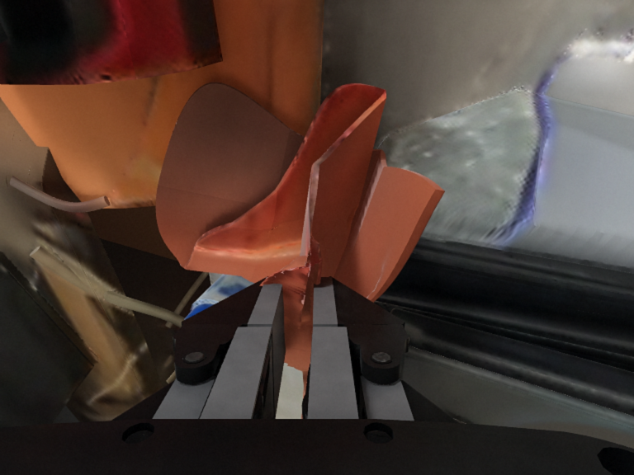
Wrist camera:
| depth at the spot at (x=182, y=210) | 18.4 cm. |
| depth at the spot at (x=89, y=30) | 11.7 cm. |
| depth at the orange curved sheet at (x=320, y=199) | 15.7 cm. |
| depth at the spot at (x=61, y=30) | 11.7 cm. |
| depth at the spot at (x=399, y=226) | 10.8 cm. |
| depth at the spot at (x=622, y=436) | 13.2 cm. |
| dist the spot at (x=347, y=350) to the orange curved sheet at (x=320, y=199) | 8.5 cm. |
